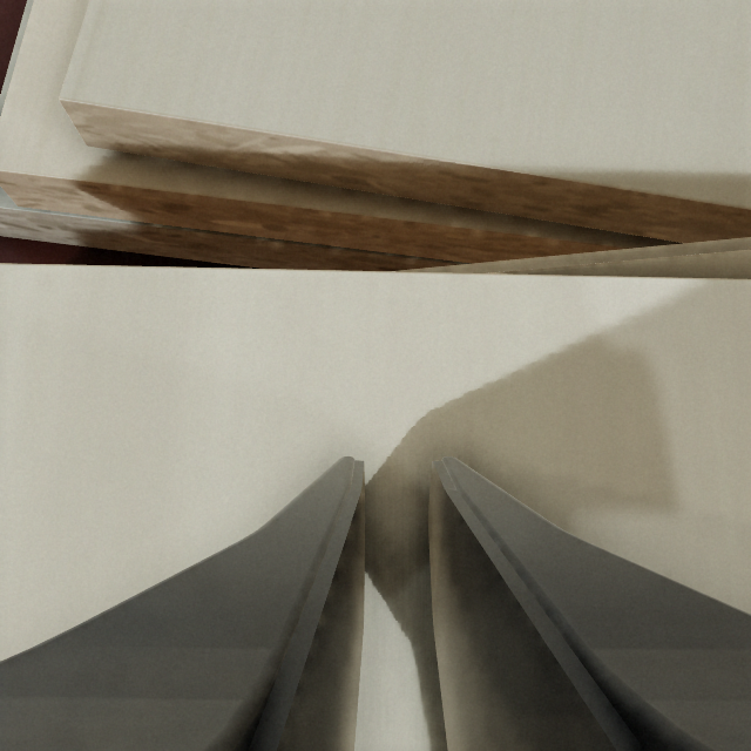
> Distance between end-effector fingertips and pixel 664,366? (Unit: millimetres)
37 millimetres
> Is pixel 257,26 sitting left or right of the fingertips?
left
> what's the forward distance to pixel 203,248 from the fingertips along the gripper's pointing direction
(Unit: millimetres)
125 millimetres
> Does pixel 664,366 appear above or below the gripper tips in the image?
above
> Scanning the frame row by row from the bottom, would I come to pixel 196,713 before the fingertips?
yes
